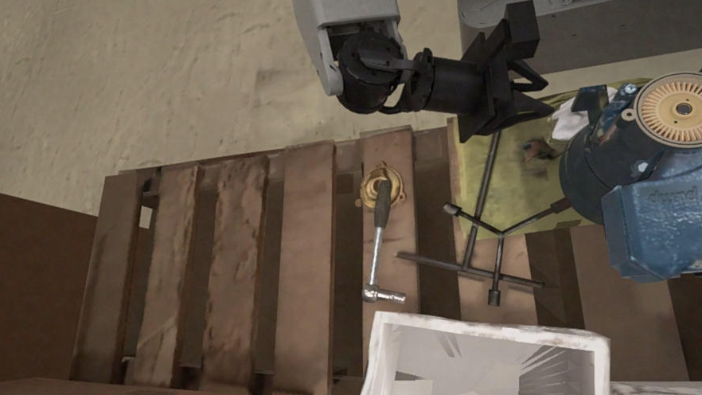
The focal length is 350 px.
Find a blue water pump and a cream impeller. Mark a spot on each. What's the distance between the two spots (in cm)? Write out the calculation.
Blue water pump: pixel (697, 189), depth: about 30.2 cm
Cream impeller: pixel (688, 127), depth: about 31.9 cm
Offset across the image: about 5.8 cm
Depth offset = 31.9 - 30.2 = 1.7 cm
Total distance = sqrt(offset across the image^2 + depth offset^2) = sqrt(5.8^2 + 1.7^2) = 6.0 cm
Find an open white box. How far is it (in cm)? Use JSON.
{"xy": [443, 381], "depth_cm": 47.4}
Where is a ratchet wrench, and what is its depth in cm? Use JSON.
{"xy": [374, 292], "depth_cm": 52.6}
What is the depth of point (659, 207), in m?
0.307
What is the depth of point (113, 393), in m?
0.580
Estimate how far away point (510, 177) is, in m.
0.528
